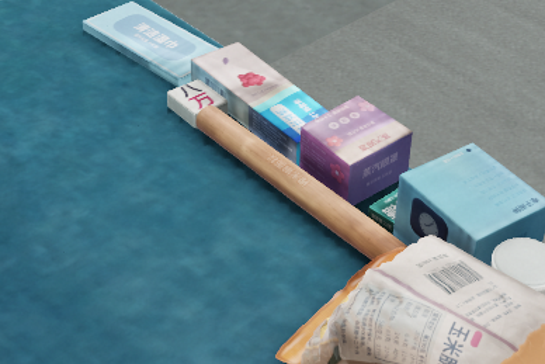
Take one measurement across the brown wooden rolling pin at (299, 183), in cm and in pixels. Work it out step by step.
Actual size ≈ 2.5 cm
Edges: (289, 197), (307, 173)
Size in the image = √((307 - 289)² + (197 - 173)²) = 30 px
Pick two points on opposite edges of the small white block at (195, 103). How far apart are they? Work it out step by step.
Actual size ≈ 4.1 cm
Edges: (175, 112), (218, 94)
Size in the image = √((218 - 175)² + (112 - 94)²) = 47 px
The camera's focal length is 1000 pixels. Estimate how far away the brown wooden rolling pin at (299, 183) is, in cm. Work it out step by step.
Depth = focal length × actual size / size in the image = 1000 × 2.5 / 30 = 83.3 cm
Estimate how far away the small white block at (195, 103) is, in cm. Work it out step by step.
Depth = focal length × actual size / size in the image = 1000 × 4.1 / 47 = 87.2 cm
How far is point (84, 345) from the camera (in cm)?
69.9
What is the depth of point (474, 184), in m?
0.745
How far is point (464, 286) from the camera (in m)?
0.651
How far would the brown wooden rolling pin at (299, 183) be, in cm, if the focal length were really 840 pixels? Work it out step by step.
Depth = focal length × actual size / size in the image = 840 × 2.5 / 30 = 70.0 cm
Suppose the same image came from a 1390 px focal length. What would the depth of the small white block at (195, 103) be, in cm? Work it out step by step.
Depth = focal length × actual size / size in the image = 1390 × 4.1 / 47 = 121.3 cm
